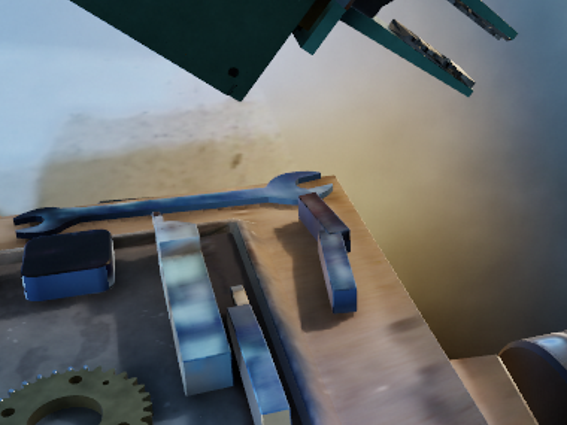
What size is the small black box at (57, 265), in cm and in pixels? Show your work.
Actual span: about 5.1 cm
Edge pixels: (21, 271), (114, 258)
Apparent span = sqrt((114 - 21)^2 + (271 - 258)^2) = 94 px
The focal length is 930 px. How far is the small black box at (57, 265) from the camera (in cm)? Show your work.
Distance = focal length * actual span / apparent span = 930 * 5.1 / 94 = 50.5 cm
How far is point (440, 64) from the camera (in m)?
0.418
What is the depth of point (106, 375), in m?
0.456
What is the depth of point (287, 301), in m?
0.526
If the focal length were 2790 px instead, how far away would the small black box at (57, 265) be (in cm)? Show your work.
Distance = focal length * actual span / apparent span = 2790 * 5.1 / 94 = 151.4 cm
